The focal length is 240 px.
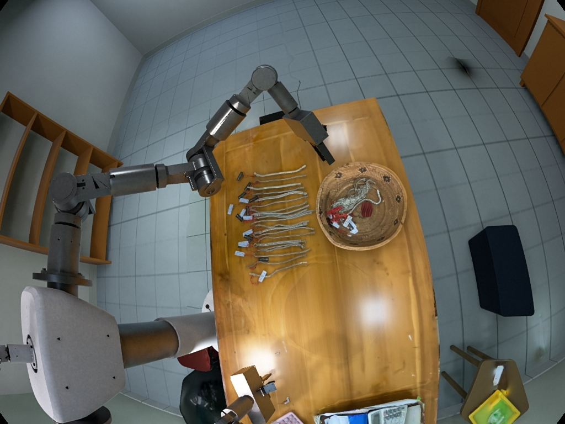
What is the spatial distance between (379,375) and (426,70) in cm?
233.6

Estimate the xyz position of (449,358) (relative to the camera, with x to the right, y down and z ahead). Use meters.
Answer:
(1.068, 0.930, 1.056)

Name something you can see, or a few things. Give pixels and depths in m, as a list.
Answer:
- woven brown basket (373, 238): 0.704 m

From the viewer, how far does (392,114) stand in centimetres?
162.8

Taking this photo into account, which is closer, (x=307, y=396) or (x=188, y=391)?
(x=307, y=396)

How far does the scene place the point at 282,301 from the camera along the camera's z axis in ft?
2.431

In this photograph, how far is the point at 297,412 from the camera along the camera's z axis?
609mm

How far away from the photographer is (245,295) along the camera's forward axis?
0.782 m

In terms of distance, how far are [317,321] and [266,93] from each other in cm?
199.6

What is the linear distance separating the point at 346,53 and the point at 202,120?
158.7 cm

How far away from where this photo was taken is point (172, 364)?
156.3cm

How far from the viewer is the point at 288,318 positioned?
2.359 ft

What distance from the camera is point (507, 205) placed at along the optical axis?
1.180 meters

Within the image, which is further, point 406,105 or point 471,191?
point 406,105

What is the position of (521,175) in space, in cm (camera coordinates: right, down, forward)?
(185.6, -28.1, 117.7)

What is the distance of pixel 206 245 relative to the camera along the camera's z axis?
69.47 inches

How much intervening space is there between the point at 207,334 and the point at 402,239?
0.801 m

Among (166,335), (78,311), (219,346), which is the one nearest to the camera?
(78,311)
